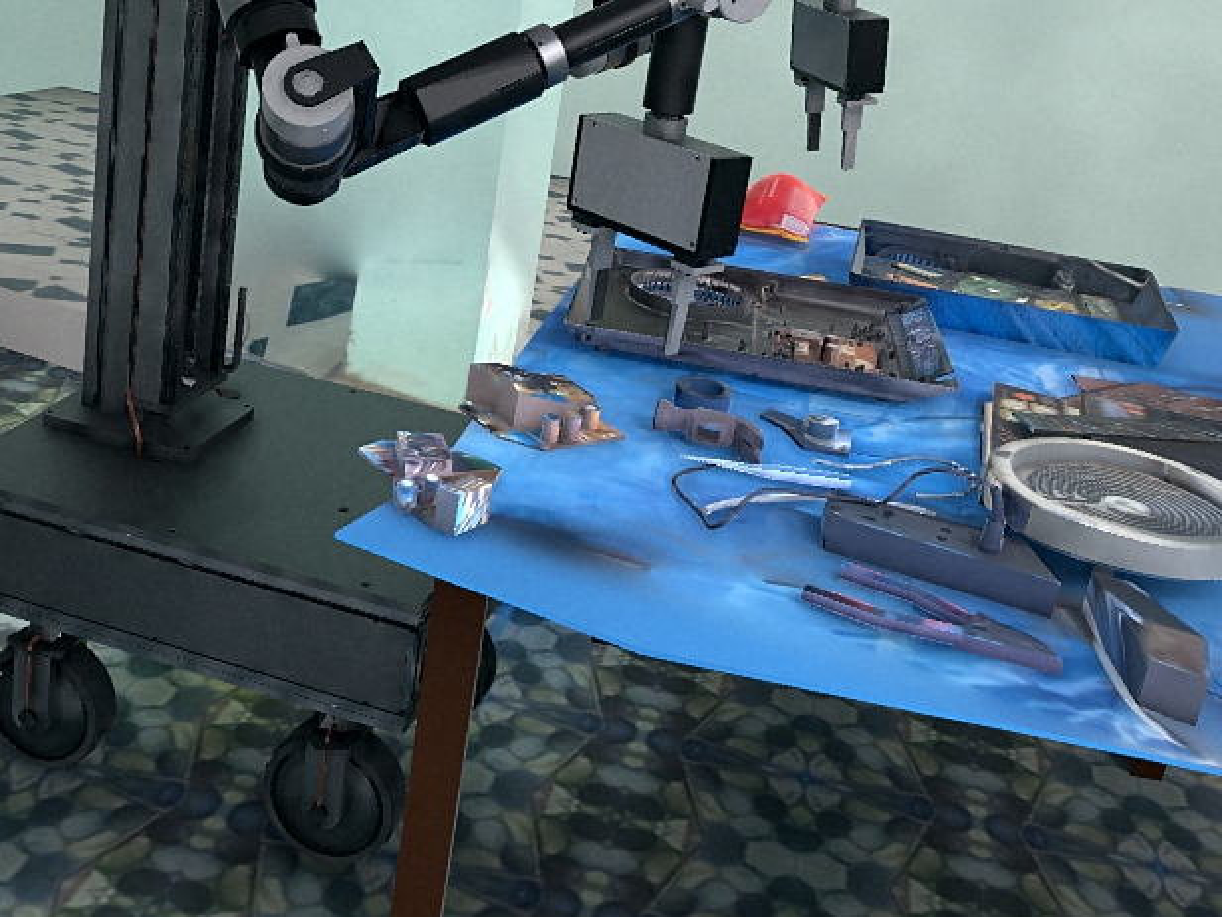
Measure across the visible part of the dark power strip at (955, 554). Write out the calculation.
True size ≈ 16.7 cm
Edges: (823, 515), (1060, 586)
Apparent size = sqrt((1060 - 823)^2 + (586 - 515)^2) = 247 px
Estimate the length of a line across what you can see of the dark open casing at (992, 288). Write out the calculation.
True size ≈ 36.9 cm
Edges: (851, 261), (1176, 324)
Apparent size = sqrt((1176 - 851)^2 + (324 - 261)^2) = 331 px
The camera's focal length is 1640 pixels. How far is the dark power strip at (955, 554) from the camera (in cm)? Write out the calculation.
Depth = focal length * true size / apparent size = 1640 * 16.7 / 247 = 110.9 cm
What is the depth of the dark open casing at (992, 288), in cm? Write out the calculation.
Depth = focal length * true size / apparent size = 1640 * 36.9 / 331 = 182.8 cm
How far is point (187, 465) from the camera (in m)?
1.771
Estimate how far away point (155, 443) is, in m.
1.780
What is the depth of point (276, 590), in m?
1.587
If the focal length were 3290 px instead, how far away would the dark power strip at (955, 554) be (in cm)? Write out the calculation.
Depth = focal length * true size / apparent size = 3290 * 16.7 / 247 = 222.4 cm
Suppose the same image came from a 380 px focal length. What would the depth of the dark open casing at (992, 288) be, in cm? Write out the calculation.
Depth = focal length * true size / apparent size = 380 * 36.9 / 331 = 42.4 cm
